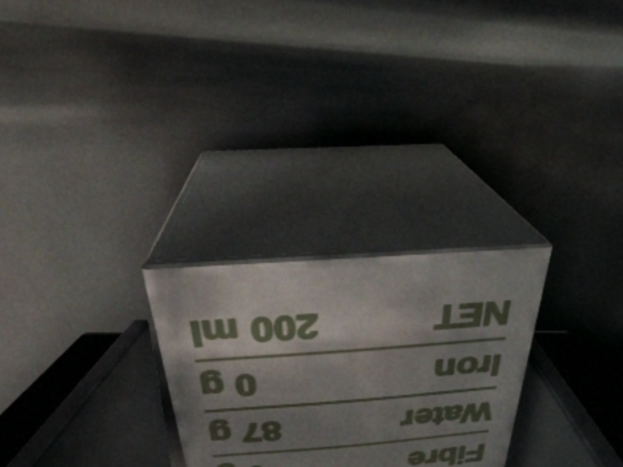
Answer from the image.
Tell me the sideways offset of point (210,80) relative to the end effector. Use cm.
Left 1.6 cm.
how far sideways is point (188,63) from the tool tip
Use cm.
Left 1.7 cm.
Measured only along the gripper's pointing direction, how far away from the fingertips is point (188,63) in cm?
0.7 cm.
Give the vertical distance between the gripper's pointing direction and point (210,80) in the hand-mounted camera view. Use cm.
Up 4.6 cm.
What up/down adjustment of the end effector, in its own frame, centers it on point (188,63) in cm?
Up 4.8 cm.
